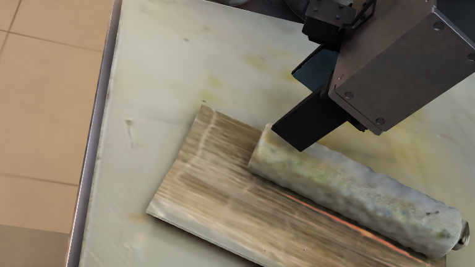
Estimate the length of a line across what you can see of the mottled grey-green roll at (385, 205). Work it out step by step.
Physical size ≈ 18.7 cm
Endpoints: (256, 144), (467, 244)
Size in pixels = sqrt((467 - 256)^2 + (244 - 144)^2) = 233 px
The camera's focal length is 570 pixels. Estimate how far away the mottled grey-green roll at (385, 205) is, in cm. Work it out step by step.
Distance = focal length * physical size / size in pixels = 570 * 18.7 / 233 = 45.7 cm
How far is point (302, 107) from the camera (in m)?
0.408
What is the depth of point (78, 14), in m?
2.107
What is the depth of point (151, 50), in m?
0.582
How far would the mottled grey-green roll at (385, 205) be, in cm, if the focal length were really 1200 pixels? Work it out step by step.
Distance = focal length * physical size / size in pixels = 1200 * 18.7 / 233 = 96.3 cm
